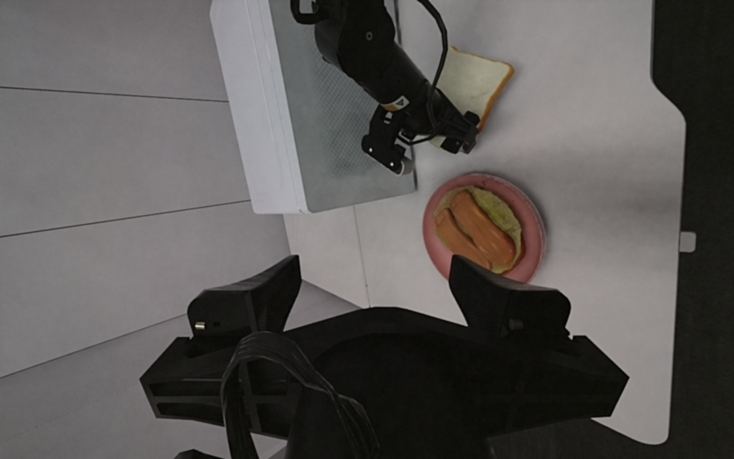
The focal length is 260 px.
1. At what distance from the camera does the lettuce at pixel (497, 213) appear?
394 mm
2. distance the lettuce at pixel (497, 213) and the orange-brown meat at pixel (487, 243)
50 mm
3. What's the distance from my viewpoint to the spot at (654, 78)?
736 mm
